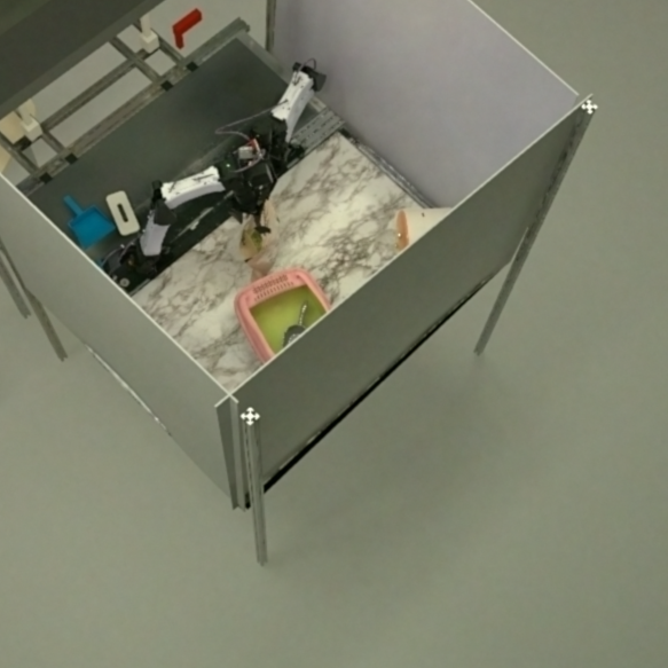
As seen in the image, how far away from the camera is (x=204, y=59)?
3.941 m

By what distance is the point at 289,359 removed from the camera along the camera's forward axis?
2.592m

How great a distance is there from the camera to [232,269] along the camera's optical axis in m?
3.613

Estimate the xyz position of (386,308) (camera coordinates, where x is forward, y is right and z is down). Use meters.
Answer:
(2.924, 0.144, -0.069)

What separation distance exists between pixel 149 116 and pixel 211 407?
60.44 inches

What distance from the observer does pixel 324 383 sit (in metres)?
3.032

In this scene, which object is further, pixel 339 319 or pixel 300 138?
pixel 300 138

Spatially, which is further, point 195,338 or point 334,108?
point 334,108

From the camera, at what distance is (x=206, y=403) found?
2.697 metres

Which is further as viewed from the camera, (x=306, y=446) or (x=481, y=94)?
(x=306, y=446)

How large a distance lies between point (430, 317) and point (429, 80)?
742 millimetres

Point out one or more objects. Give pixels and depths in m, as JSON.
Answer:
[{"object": "blue dustpan", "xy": [92, 226], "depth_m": 3.648}]

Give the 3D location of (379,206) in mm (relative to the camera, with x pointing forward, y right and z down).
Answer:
(3734, 159, -442)

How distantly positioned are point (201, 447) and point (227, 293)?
2.063 feet

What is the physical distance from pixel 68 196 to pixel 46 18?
221.7 centimetres

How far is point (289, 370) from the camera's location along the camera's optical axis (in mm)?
2667

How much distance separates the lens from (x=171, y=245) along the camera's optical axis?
3.635m

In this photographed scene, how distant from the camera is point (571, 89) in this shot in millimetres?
2837
